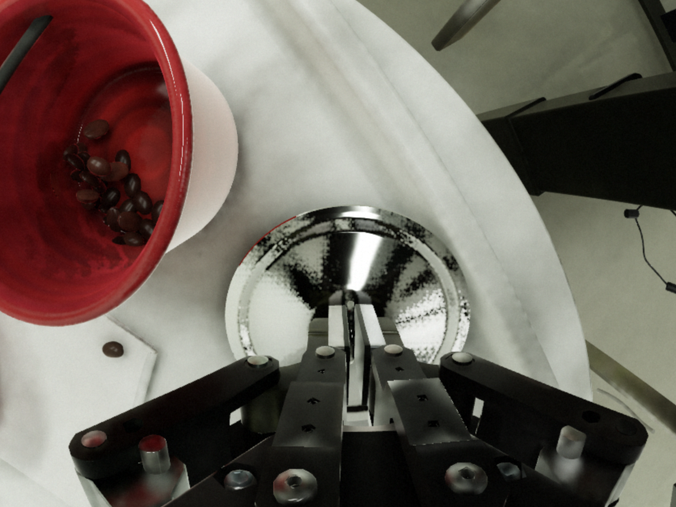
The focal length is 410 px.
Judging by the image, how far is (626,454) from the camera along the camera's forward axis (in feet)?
0.21

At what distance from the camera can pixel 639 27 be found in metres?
0.81

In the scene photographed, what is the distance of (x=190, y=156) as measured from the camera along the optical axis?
8.1 cm

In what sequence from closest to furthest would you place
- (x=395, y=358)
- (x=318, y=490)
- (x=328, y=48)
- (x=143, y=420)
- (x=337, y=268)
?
(x=318, y=490)
(x=143, y=420)
(x=395, y=358)
(x=328, y=48)
(x=337, y=268)

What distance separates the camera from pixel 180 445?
0.08m

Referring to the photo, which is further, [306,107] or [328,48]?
[306,107]

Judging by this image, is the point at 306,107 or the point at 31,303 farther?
the point at 306,107

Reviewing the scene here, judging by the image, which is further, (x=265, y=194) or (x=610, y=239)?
(x=610, y=239)

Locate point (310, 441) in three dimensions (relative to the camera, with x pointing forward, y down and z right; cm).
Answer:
(6.7, 3.3, -0.5)

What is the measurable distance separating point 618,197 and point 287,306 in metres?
0.23

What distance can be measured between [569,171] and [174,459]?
0.31 m

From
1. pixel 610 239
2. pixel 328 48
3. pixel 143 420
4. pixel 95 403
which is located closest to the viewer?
pixel 143 420

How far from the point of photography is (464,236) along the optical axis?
0.15 m

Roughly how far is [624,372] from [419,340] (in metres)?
0.13

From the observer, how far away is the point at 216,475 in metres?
0.07

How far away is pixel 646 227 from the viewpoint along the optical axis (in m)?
0.93

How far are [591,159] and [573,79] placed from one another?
2.662 feet

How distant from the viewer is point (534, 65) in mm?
836

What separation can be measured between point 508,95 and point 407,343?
2.867 ft

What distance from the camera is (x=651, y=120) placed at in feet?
0.55

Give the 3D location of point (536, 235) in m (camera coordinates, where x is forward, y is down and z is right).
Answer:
(0.174, -0.008, 0.091)

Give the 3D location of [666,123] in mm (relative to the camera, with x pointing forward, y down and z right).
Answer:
(157, -65, 167)

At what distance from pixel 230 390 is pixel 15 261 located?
8.1 centimetres
